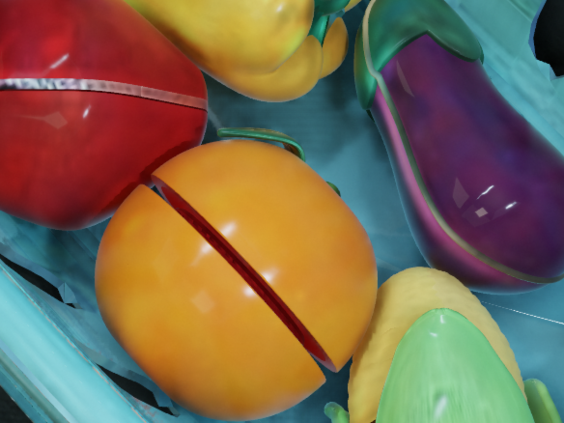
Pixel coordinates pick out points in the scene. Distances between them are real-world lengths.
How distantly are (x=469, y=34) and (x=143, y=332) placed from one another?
0.347 ft

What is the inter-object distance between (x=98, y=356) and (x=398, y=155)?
8.3 centimetres

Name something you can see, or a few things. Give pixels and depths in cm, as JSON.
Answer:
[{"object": "purple eggplant", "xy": [505, 234], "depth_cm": 52.6}, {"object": "red food", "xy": [18, 53], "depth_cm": 52.0}, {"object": "orange food", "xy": [246, 367], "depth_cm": 50.5}]

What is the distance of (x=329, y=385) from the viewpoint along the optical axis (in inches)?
21.72

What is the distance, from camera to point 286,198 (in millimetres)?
508

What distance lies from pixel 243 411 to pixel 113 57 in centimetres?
7.9

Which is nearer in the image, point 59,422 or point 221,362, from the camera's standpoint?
point 59,422

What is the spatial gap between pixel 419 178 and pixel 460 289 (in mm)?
25

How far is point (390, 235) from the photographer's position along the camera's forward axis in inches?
22.18

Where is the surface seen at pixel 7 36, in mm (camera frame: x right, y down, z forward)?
(-58, -37, 522)

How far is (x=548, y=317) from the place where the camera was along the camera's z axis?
55.7 cm

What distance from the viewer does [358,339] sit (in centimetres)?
52.2

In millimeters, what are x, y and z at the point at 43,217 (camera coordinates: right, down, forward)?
(-51, 1, 533)

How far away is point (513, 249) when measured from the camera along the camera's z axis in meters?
0.53

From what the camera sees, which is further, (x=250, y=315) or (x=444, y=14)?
(x=444, y=14)

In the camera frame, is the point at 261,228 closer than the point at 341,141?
Yes

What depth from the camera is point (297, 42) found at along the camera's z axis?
535mm

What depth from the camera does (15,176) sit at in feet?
1.72
